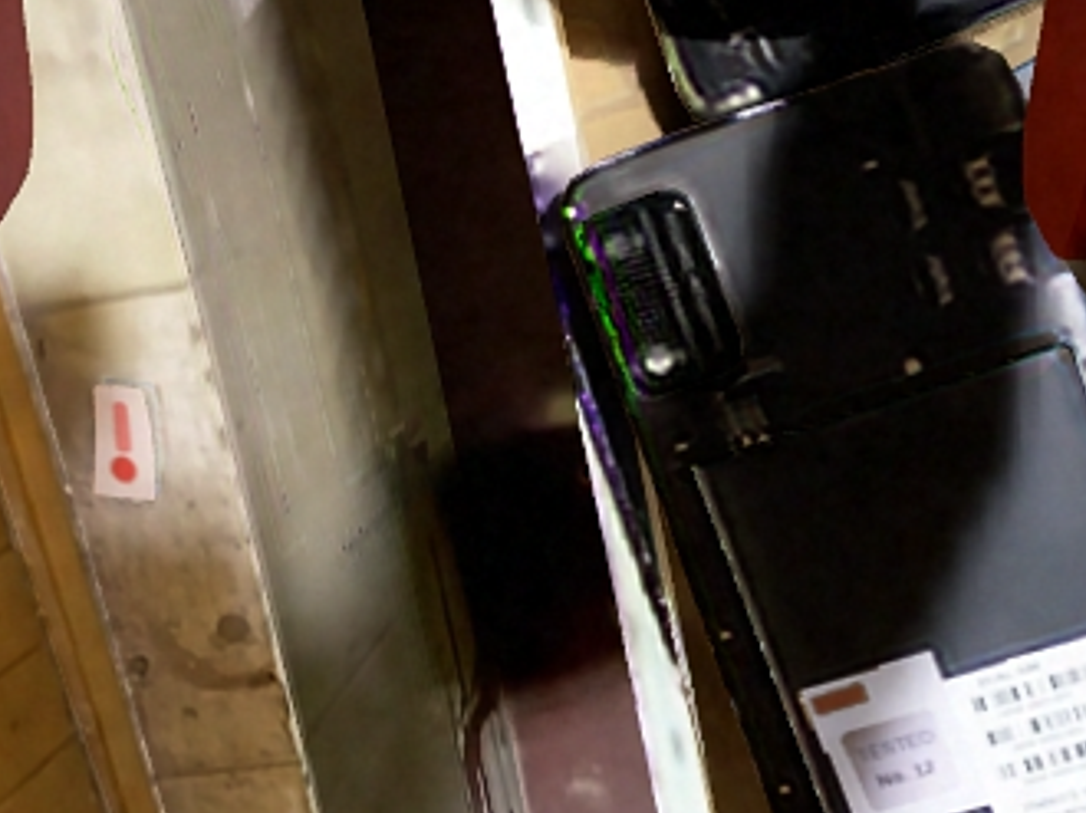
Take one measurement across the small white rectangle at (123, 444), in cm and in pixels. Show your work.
Actual span: about 4.7 cm
Edge pixels: (123, 385), (123, 497)
Span in pixels = 497 - 385 = 112 px
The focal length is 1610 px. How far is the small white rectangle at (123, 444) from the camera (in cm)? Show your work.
Distance = focal length * actual span / span in pixels = 1610 * 4.7 / 112 = 67.6 cm
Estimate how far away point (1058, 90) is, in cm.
14.7
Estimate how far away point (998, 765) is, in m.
0.253
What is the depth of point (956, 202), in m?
0.233
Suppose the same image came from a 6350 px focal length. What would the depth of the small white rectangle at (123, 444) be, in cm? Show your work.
Distance = focal length * actual span / span in pixels = 6350 * 4.7 / 112 = 266.5 cm
